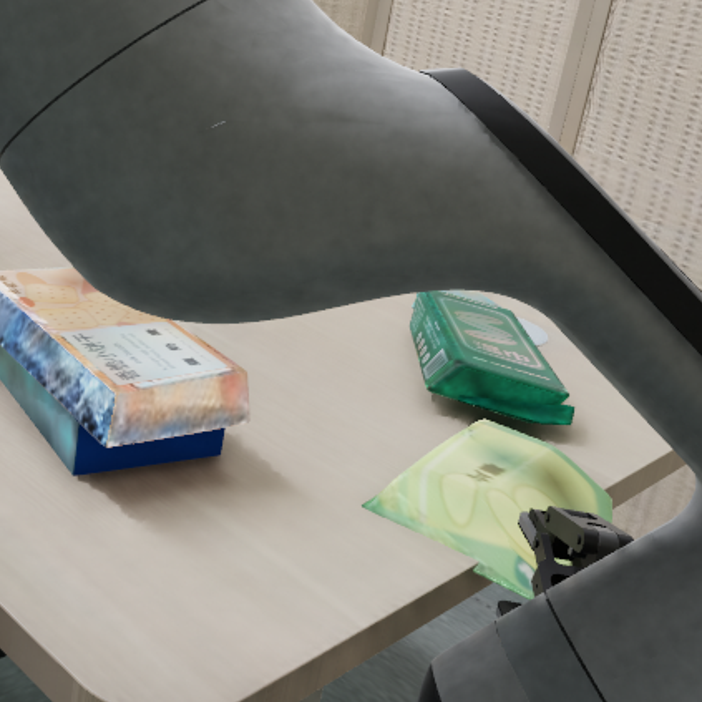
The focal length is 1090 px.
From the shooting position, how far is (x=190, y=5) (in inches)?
11.20

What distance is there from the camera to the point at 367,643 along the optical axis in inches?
23.44

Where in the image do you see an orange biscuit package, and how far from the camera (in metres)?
(140,390), 0.627 metres

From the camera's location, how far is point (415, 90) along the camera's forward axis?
311 millimetres

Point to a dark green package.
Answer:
[473, 332]

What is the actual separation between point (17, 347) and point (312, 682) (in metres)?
0.292

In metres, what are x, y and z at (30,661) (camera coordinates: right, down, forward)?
(-0.156, 0.150, 0.528)

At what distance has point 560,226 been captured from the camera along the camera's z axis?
1.030ft

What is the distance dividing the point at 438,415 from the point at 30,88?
58.6 centimetres

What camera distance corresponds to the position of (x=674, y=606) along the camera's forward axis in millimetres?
340

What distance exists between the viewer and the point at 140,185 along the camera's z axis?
29.0 centimetres

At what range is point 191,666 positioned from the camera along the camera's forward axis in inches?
20.87

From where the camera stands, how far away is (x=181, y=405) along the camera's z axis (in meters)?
0.649

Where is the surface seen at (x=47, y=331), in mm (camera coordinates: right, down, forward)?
(-194, -12, 681)

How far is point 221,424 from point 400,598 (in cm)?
14.7
